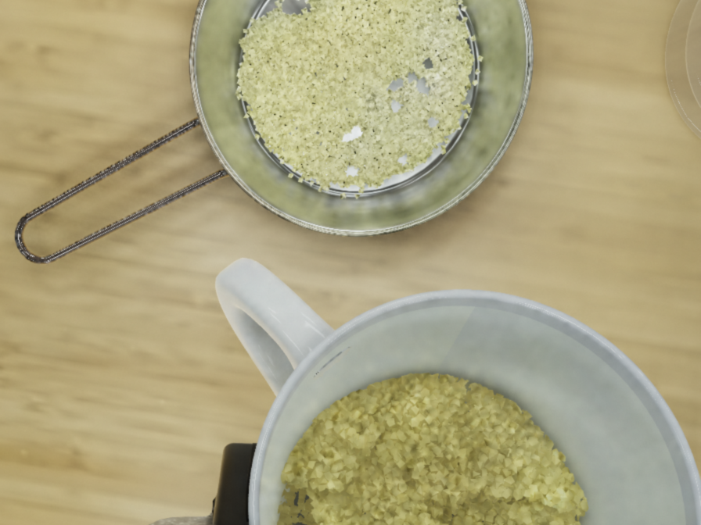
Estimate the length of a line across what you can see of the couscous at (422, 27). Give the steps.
True size ≈ 2.7 cm
Endpoints: (384, 38), (456, 18)
Size in pixels = √((456 − 384)² + (38 − 18)²) = 75 px
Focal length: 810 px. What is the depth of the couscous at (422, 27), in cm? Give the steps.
Depth = focal length × true size / size in pixels = 810 × 2.7 / 75 = 29.2 cm
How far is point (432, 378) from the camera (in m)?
0.17
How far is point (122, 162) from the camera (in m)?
0.30
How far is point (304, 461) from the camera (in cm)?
17.1
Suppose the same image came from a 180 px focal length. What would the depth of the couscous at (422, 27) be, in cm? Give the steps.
Depth = focal length × true size / size in pixels = 180 × 2.7 / 75 = 6.5 cm
